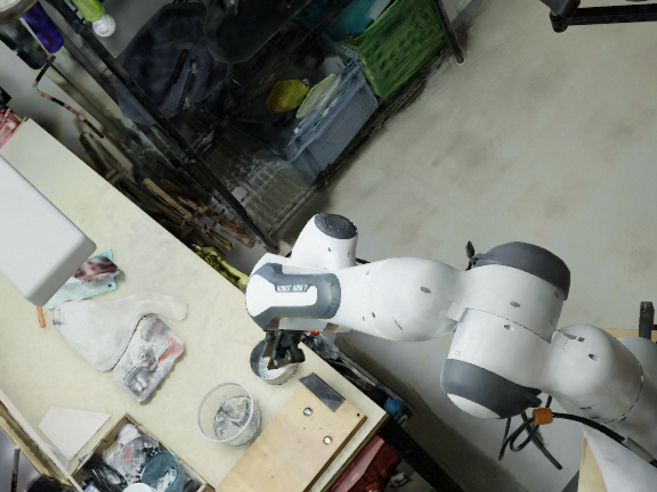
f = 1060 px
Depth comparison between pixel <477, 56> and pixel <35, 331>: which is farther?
Pixel <477, 56>
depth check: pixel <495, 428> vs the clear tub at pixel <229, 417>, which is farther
Pixel <495, 428>
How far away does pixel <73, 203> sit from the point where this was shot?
2.35 m
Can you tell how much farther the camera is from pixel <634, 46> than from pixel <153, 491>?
1.44 m
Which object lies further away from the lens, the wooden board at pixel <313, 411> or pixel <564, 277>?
The wooden board at pixel <313, 411>
